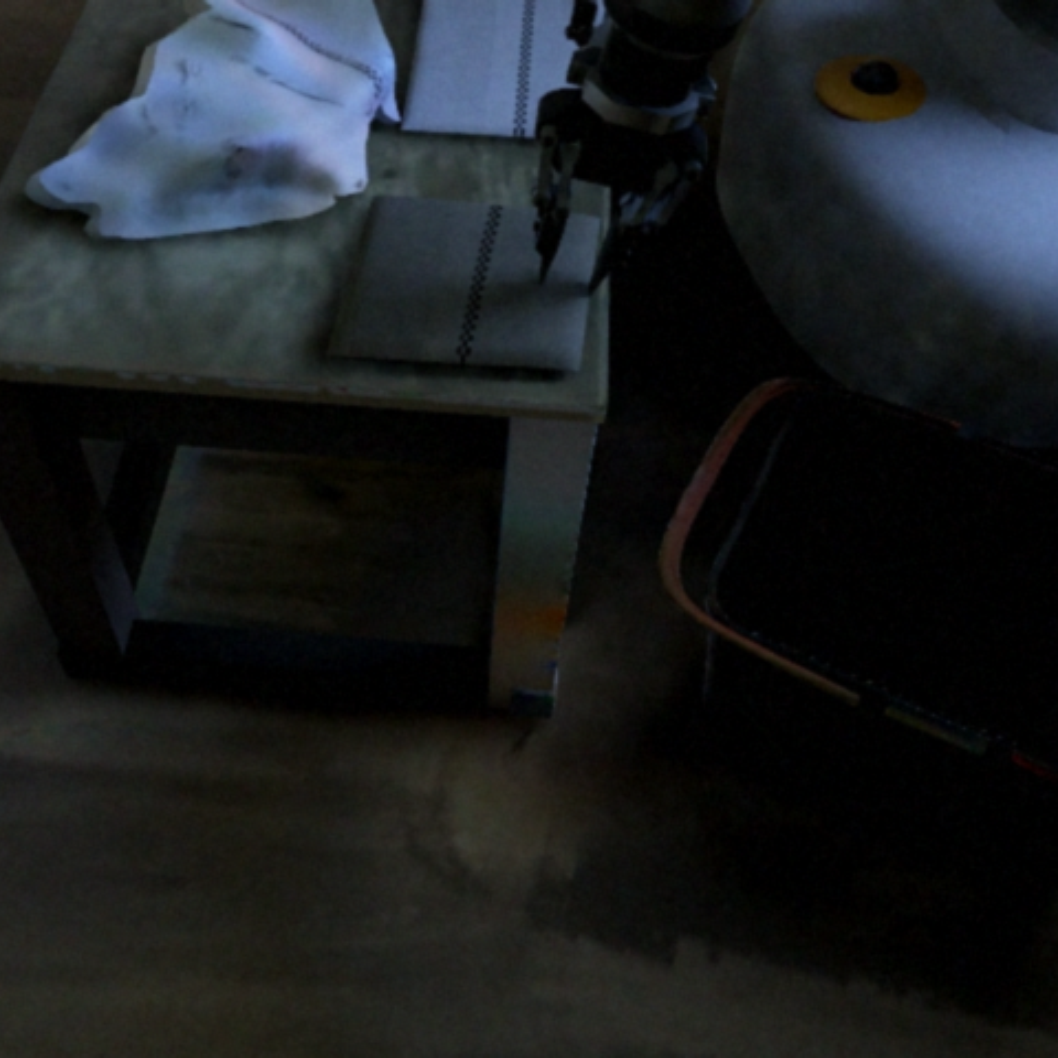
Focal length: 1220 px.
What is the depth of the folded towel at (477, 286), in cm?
73.5
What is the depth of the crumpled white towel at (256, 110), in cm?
80.4
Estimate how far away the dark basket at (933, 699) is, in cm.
94.3
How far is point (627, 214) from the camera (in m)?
0.68
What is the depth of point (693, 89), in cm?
62.0
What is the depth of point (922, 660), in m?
1.03
